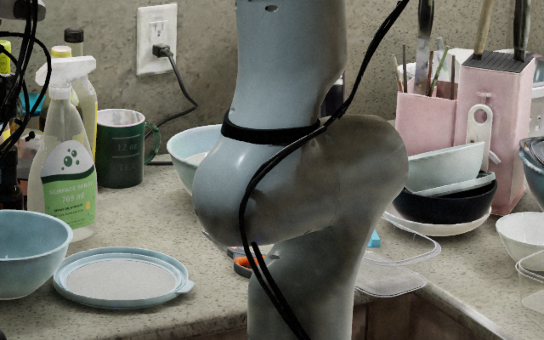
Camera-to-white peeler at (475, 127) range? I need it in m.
It's 2.74 metres away.
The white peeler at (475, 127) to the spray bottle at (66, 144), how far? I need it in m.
Roughly 0.65 metres in a straight line.
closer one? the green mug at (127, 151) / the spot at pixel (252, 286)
I'd say the spot at pixel (252, 286).
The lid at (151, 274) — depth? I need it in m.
I'd say 2.49 metres.
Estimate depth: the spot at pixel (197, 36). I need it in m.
About 2.94 metres.
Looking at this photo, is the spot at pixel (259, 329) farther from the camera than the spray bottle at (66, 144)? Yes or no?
No.
